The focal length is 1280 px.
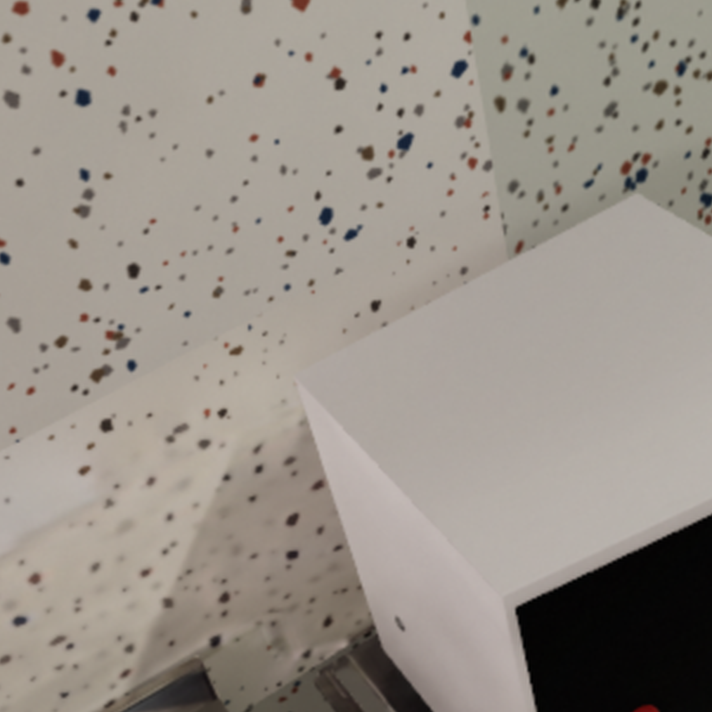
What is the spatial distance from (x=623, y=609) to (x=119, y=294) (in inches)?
24.89

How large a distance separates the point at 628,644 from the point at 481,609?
16.0cm

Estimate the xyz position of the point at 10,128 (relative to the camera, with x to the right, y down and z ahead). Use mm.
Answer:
(-330, -215, 1272)

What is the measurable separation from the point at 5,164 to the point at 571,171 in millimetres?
728

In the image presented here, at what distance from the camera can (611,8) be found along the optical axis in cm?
158.0

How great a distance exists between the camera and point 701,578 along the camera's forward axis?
1230 mm

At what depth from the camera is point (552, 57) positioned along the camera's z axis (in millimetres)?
1568

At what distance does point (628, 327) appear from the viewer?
1.384 meters

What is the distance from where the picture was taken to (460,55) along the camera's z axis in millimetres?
1499

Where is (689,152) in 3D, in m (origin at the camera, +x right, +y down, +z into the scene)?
(0.456, -0.275, 1.762)

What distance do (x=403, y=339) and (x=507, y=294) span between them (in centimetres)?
13.3

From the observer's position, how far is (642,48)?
1.634 m

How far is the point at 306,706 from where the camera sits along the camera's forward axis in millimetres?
1883

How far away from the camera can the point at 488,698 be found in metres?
1.351

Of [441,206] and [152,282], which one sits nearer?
[152,282]
